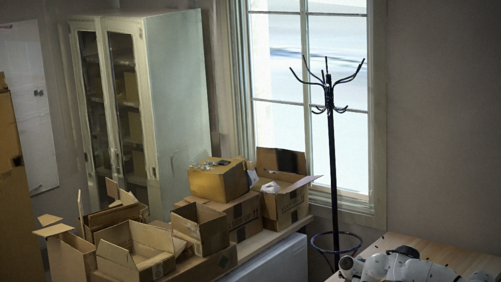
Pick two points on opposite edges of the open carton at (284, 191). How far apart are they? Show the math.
Physical span ≈ 56.2 cm
Endpoints: (278, 232), (291, 150)
Span in pixels = √((291 − 278)² + (232 − 150)²) = 83 px
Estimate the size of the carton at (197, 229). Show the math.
Physical span ≈ 29.1 cm
Endpoints: (179, 236), (227, 218)
Span in pixels = √((227 − 179)² + (236 − 218)²) = 51 px
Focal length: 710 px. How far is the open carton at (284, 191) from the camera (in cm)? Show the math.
Distance from the camera = focal length × physical span ÷ span in pixels = 710 × 56.2 ÷ 83 = 480.7 cm
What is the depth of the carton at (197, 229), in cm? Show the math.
Distance from the camera = focal length × physical span ÷ span in pixels = 710 × 29.1 ÷ 51 = 405.1 cm
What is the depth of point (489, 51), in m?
3.72
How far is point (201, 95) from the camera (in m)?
4.87
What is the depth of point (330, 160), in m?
4.21
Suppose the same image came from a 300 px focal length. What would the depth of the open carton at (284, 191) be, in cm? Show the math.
Distance from the camera = focal length × physical span ÷ span in pixels = 300 × 56.2 ÷ 83 = 203.1 cm
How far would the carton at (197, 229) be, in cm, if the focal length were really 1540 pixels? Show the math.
Distance from the camera = focal length × physical span ÷ span in pixels = 1540 × 29.1 ÷ 51 = 878.7 cm
